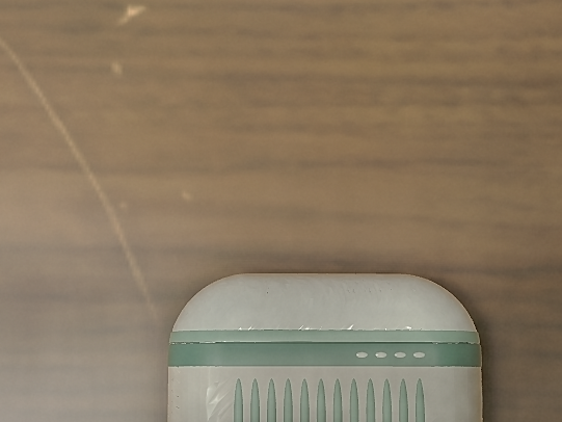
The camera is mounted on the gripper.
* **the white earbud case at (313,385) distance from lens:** 7.8 in
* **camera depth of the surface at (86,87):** 9.0 in
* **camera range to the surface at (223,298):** 8.0 in
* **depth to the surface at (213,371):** 7.8 in
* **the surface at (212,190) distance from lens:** 8.9 in
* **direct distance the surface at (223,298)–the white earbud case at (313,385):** 0.9 in
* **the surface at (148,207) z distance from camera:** 8.8 in
